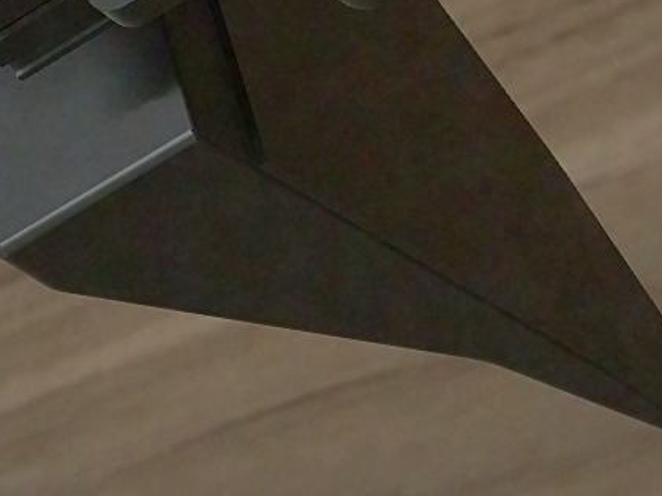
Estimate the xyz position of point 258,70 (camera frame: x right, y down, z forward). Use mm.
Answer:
(-6, -15, 370)

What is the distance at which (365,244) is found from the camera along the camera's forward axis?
37.4cm

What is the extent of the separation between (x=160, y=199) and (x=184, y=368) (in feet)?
0.516

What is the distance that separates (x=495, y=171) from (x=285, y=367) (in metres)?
0.110

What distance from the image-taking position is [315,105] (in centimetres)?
37.6

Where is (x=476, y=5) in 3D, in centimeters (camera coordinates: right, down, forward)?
(1.7, -2.8, 52.2)

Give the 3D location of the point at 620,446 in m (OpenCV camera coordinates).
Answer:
(0.030, 0.021, 0.473)

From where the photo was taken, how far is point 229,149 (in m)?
0.359

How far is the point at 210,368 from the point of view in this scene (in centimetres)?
51.5

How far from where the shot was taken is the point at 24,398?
531mm

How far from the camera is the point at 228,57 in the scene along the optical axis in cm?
36.8

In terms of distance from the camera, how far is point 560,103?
1.658 ft

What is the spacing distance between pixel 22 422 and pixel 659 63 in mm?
88

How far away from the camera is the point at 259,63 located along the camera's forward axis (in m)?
0.370

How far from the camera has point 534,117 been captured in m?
0.506
